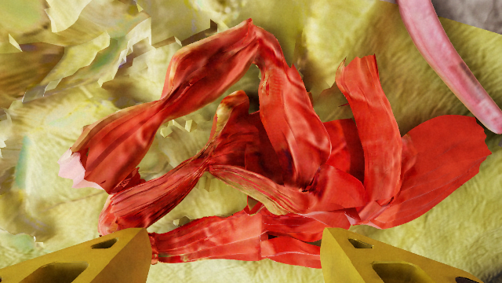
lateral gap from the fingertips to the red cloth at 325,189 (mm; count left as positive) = -34
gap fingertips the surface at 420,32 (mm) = 116
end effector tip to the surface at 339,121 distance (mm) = 78
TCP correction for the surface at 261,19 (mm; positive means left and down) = (-9, -60)
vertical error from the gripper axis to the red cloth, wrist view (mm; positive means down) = -2
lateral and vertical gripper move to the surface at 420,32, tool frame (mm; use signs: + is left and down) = (-78, -54)
